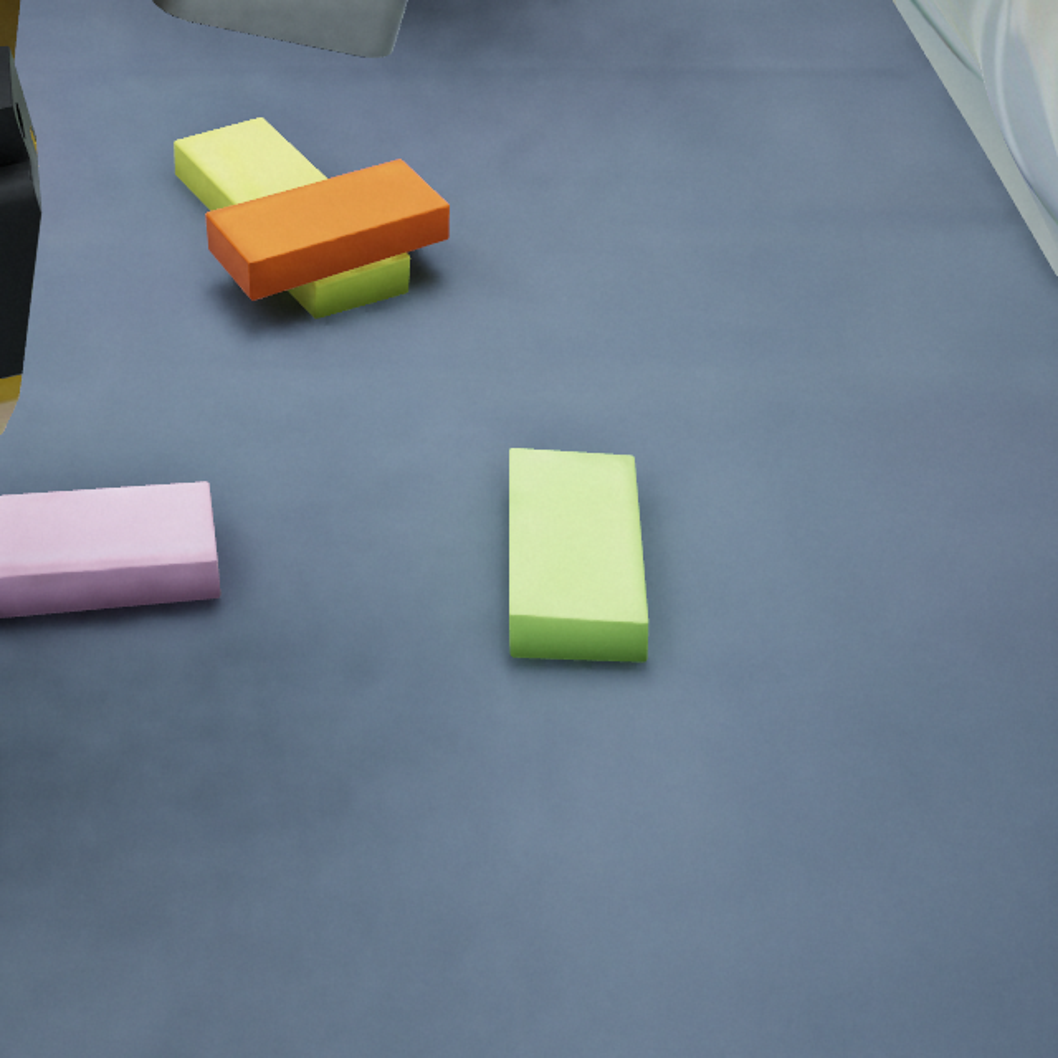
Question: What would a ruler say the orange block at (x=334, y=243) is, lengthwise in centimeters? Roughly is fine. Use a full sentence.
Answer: Lengthwise, the orange block at (x=334, y=243) comes in at around 6 centimeters.

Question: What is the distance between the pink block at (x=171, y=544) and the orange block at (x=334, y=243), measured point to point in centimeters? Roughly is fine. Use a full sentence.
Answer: The orange block at (x=334, y=243) lies at a distance from the pink block at (x=171, y=544) of about 12 centimeters.

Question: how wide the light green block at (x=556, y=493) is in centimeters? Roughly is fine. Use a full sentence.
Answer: From the image, the width of the light green block at (x=556, y=493) is estimated at 3 centimeters.

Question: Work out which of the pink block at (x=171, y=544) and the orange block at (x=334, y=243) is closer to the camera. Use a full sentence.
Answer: Between the orange block at (x=334, y=243) and the pink block at (x=171, y=544), the nearer to the camera turns out to be the pink block.

